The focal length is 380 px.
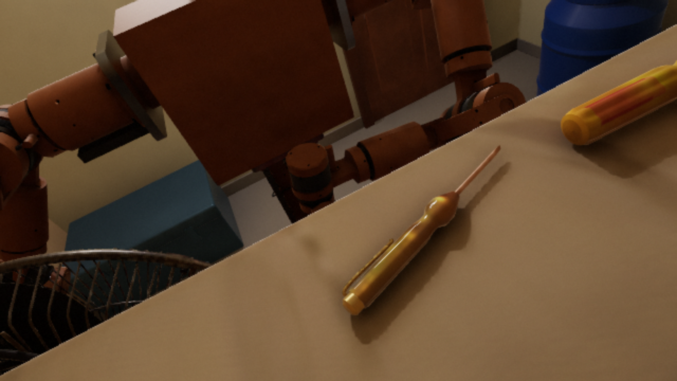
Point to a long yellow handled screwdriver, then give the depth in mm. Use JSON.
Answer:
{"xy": [658, 84], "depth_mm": 194}

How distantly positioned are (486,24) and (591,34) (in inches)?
55.38

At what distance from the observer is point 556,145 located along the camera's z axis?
0.208 metres

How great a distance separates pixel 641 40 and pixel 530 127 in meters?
1.951

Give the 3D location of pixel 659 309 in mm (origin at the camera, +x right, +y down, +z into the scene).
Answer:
(118, 44, 140)

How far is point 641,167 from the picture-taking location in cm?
18.4

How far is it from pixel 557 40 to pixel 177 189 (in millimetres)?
2040

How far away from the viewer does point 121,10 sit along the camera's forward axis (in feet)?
2.026

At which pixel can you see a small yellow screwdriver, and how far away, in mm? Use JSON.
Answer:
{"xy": [367, 285], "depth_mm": 167}

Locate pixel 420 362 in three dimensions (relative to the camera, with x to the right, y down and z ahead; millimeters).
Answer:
(32, 67, 150)

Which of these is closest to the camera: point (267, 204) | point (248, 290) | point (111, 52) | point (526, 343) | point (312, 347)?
point (526, 343)

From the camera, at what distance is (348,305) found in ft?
0.540

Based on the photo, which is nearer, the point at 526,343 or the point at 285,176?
the point at 526,343

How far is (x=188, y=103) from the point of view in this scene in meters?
0.607

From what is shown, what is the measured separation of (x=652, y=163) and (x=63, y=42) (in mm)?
2135

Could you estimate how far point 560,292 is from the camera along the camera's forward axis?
0.504 ft

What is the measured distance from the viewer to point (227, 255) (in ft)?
6.988

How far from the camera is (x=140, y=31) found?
0.525m

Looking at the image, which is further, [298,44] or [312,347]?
[298,44]
